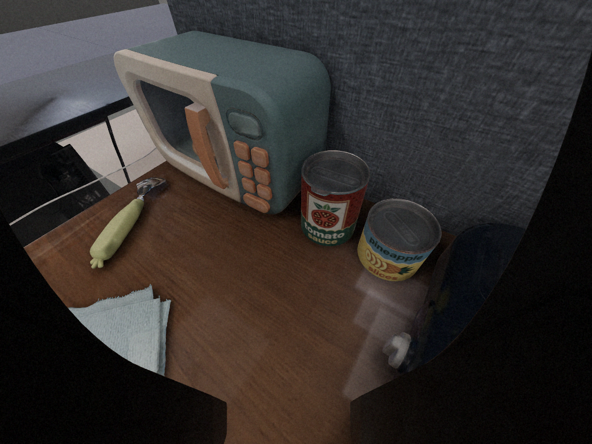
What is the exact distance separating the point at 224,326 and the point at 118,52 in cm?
30.0

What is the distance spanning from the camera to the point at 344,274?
251 mm

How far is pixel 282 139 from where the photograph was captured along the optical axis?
213 mm

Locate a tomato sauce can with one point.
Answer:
(336, 219)

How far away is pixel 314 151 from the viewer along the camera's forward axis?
0.282 metres

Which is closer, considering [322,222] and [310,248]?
[322,222]

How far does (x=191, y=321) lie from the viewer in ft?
0.729

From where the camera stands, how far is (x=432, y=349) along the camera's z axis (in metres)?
0.166

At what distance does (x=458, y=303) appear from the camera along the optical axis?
18.5cm

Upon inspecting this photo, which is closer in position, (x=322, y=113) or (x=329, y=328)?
(x=329, y=328)

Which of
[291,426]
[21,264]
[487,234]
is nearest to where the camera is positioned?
[21,264]

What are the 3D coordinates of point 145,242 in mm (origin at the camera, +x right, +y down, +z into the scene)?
(-175, 24, 280)

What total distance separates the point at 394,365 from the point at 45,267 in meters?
0.358

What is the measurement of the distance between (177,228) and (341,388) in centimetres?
24.3

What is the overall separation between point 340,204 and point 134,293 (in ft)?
0.707

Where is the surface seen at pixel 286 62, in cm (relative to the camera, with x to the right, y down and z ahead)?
(-0.9, -14.9, 22.4)

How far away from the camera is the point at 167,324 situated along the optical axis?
0.725 ft

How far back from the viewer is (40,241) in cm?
28.2
